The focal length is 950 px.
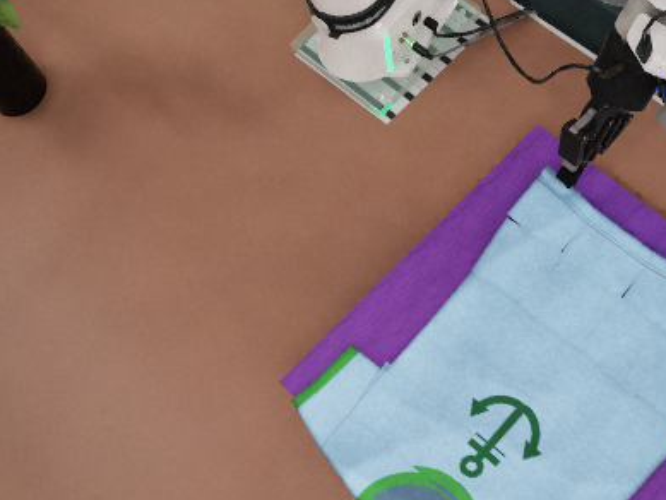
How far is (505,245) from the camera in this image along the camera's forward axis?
3.801ft

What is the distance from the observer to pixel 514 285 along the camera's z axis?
114.6cm

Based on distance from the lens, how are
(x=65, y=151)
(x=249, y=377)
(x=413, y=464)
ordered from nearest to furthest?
(x=413, y=464) → (x=249, y=377) → (x=65, y=151)

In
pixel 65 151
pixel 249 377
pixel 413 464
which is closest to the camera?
pixel 413 464

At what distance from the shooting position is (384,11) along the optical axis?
1311 millimetres

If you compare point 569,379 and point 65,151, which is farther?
point 65,151

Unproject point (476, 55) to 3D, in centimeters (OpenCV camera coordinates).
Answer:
(21.3, -28.7, 141.6)

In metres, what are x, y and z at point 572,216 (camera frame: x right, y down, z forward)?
(0.285, -0.040, 1.129)

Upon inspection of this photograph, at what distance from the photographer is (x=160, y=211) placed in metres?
1.418

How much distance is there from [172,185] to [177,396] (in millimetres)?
324

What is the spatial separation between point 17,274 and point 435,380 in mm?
671

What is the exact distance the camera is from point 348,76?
55.44 inches

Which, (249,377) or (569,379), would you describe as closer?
(569,379)

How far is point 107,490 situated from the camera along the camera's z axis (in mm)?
1269

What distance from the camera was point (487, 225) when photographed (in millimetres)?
1192

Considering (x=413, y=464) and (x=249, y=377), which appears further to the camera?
(x=249, y=377)

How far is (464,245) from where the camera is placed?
3.896 feet

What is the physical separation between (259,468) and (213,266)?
0.986ft

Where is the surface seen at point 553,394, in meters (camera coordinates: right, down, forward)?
(0.256, 0.168, 1.091)

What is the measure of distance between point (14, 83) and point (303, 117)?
444mm

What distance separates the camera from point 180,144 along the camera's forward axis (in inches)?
57.31

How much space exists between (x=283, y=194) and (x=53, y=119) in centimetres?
40.9

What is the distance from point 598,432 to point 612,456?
0.099ft
